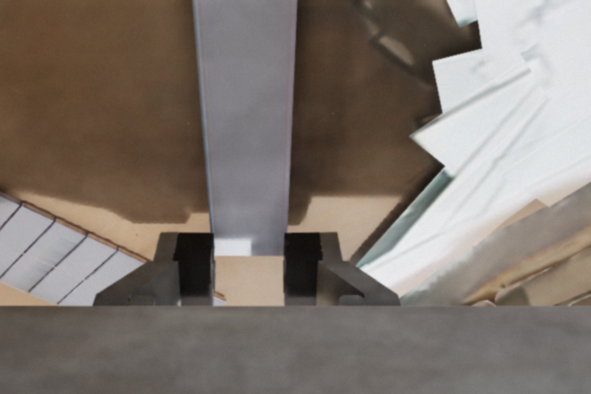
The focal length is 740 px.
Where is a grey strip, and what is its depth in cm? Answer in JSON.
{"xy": [245, 196], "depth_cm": 18.8}
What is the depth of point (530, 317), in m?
0.15
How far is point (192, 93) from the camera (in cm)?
18.1
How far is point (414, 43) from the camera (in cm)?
16.9
